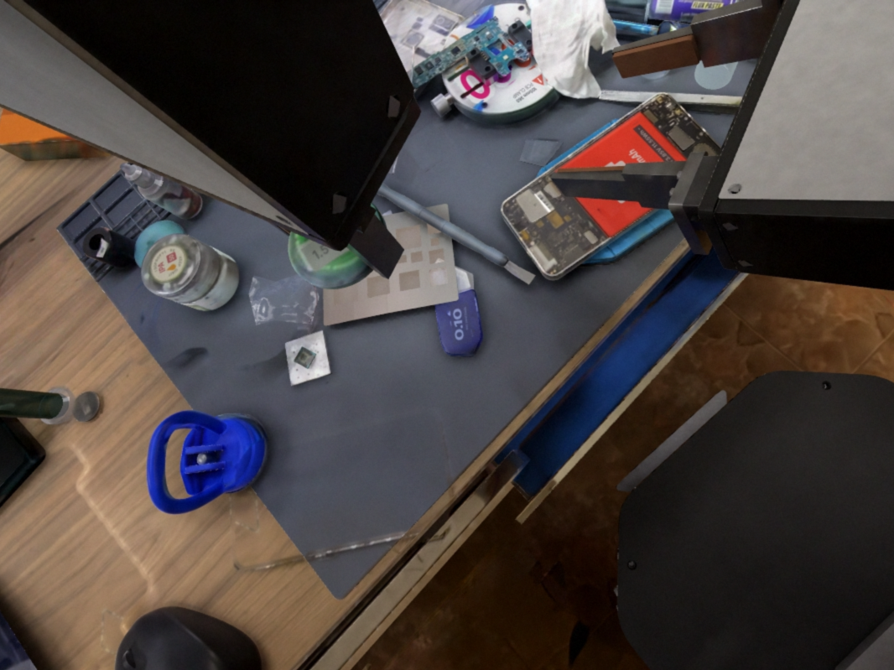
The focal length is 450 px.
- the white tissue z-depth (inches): 13
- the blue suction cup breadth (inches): 3
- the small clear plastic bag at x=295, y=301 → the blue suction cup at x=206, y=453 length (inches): 5
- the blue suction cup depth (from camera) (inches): 12
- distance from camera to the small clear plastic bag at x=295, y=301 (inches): 13
